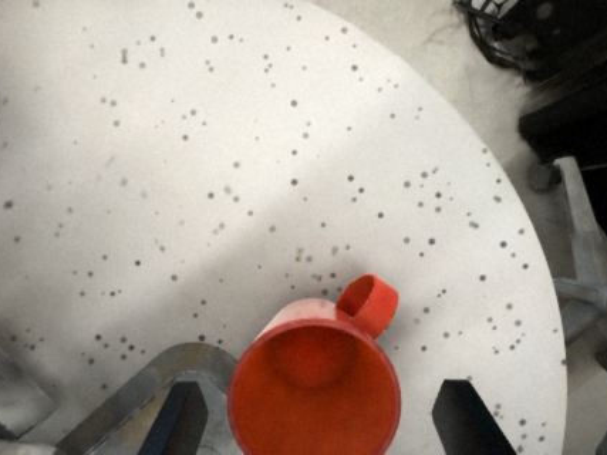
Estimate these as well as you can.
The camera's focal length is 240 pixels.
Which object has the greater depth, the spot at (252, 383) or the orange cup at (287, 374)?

I think the orange cup at (287, 374).

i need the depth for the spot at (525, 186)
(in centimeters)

The camera is 66.0 cm from the spot at (525, 186).

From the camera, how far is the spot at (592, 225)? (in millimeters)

The spot at (592, 225) sits about 524 mm away.

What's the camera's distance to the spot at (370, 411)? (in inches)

Approximately 3.6 in.

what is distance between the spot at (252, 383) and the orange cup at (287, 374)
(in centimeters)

Somewhere around 2.7 cm.

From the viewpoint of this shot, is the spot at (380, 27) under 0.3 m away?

no

